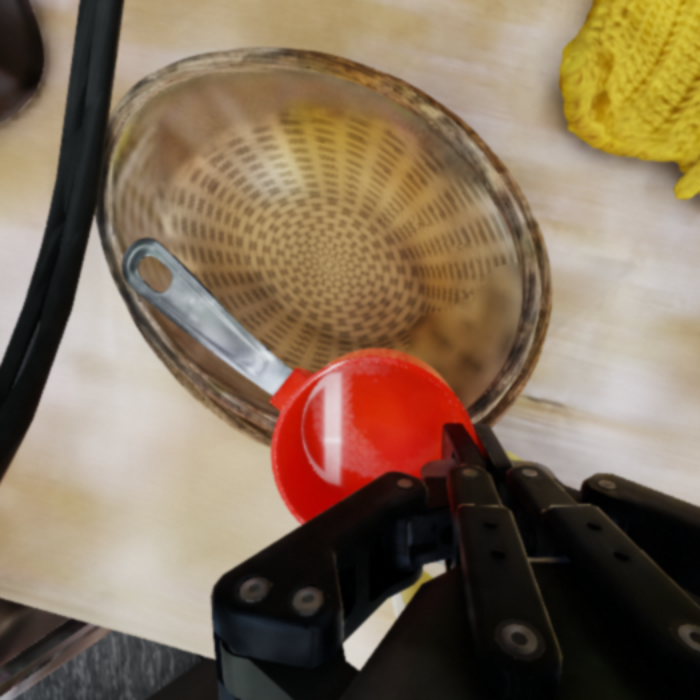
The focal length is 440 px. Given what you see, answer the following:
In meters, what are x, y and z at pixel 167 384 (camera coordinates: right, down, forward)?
(-0.126, 0.025, 0.316)

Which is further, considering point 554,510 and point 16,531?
point 16,531

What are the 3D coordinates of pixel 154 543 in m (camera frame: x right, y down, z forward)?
(-0.143, 0.143, 0.333)

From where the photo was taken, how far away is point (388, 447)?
0.615 feet

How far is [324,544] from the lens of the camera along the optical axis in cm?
8.9

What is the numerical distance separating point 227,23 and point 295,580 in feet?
1.055

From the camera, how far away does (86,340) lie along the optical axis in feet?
1.053

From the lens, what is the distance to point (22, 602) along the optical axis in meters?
0.355

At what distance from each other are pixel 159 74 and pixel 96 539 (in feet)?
1.023

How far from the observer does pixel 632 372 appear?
0.890 feet

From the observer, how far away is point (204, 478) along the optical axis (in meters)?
0.321

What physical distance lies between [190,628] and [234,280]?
0.264 metres

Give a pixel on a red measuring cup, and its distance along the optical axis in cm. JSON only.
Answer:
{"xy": [380, 412], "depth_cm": 18.6}

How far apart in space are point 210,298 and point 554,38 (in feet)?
0.832

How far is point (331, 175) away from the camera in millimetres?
257

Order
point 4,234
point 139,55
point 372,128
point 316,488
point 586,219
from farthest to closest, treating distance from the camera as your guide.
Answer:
point 4,234 > point 139,55 > point 586,219 > point 372,128 > point 316,488

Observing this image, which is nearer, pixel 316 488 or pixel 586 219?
pixel 316 488

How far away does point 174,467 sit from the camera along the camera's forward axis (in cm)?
32.3
